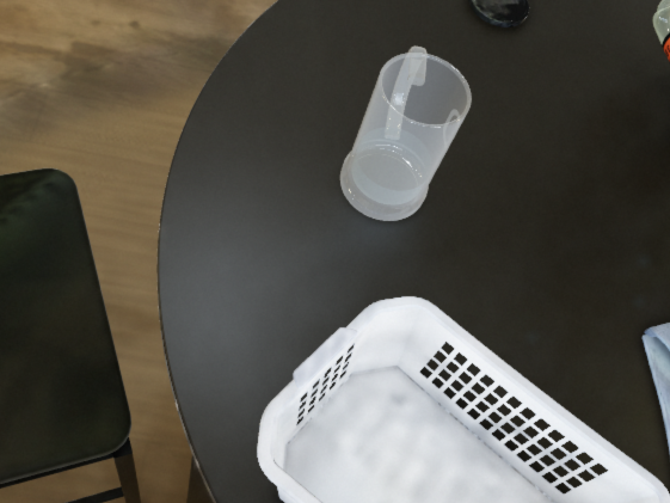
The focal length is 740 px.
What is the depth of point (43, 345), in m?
0.937
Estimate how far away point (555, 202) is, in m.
0.812
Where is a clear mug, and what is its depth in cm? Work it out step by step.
Location: (423, 120)
Endpoints: (363, 213), (440, 58)
Span in pixels = √((440 - 363)² + (213 - 58)²) = 173 px
True span ≈ 16.6 cm
Distance from the camera = focal length · true span / span in pixels = 740 · 16.6 / 173 = 71.0 cm
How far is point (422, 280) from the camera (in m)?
0.736
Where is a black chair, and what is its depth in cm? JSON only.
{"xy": [47, 351], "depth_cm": 93.4}
